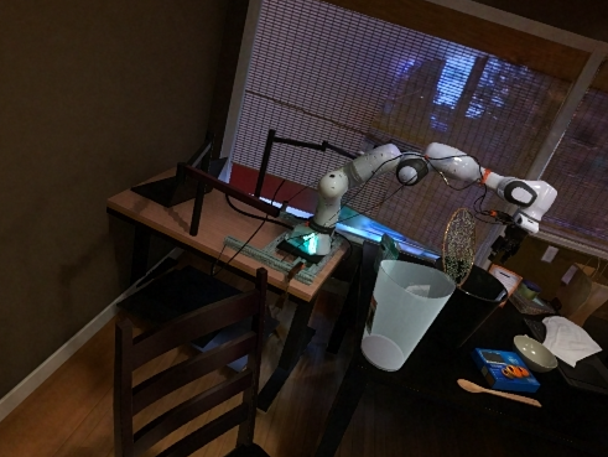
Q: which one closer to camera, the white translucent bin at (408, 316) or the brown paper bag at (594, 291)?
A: The white translucent bin
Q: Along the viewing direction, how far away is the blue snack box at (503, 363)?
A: Around 4.4 feet
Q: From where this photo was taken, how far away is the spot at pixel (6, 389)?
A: Around 5.0 feet
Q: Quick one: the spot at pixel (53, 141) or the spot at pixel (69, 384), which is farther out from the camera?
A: The spot at pixel (69, 384)
